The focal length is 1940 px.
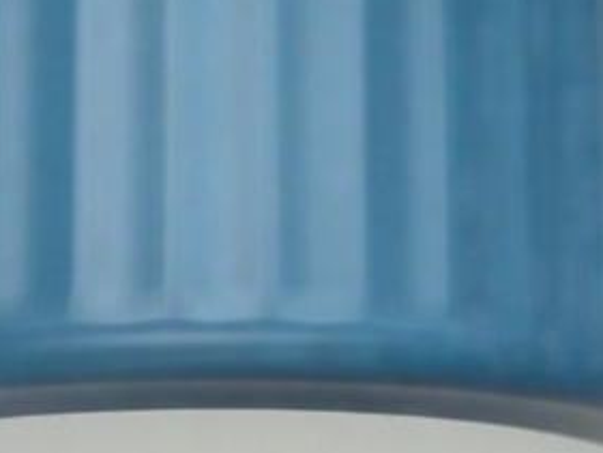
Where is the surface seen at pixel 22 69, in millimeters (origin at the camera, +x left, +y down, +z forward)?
(16, -9, 112)

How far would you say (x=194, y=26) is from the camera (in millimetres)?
111

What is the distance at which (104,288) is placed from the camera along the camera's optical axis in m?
0.11

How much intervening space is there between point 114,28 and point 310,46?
1.1 cm

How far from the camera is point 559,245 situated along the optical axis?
11.5 cm

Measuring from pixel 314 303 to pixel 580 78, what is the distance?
24 mm

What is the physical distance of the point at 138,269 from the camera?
108 mm

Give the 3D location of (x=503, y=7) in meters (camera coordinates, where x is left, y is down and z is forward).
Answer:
(-0.012, -0.013, 0.117)

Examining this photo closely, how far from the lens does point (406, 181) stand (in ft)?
0.36

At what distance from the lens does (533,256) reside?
0.11 metres

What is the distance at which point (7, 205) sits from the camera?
110 mm

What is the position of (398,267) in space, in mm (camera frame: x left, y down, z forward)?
(-5, 2, 110)

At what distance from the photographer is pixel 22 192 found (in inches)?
4.33

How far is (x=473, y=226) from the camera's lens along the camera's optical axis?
0.11 meters
